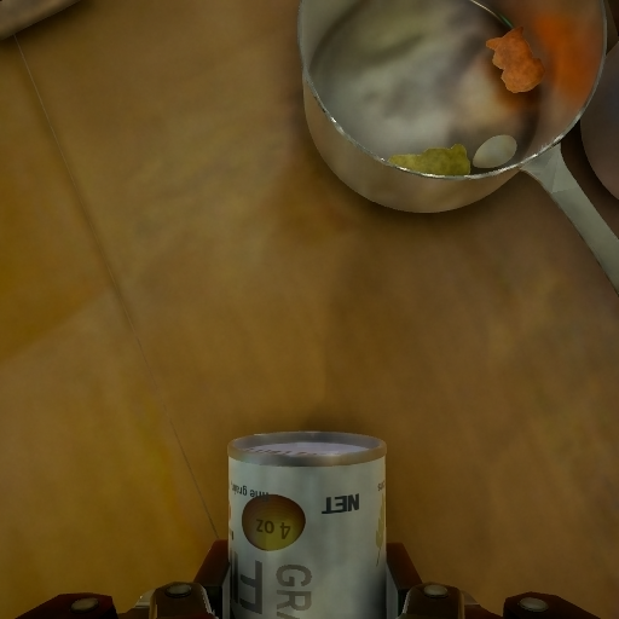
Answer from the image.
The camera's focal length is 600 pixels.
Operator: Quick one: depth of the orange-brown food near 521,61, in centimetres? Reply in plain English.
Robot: Along the camera's viewing axis, the orange-brown food near 521,61 is 19.4 cm out.
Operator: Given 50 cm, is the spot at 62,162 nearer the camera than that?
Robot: Yes
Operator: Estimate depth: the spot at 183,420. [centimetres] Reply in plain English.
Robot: The range from the camera to the spot at 183,420 is 19.7 cm.
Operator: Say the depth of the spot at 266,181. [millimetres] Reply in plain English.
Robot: From the viewpoint of this photo, the spot at 266,181 is 203 mm away.
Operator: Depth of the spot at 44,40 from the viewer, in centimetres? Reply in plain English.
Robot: From the viewpoint of this photo, the spot at 44,40 is 20.7 cm away.
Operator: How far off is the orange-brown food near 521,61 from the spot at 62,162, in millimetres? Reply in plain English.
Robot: The straight-line distance between the spot at 62,162 and the orange-brown food near 521,61 is 157 mm.
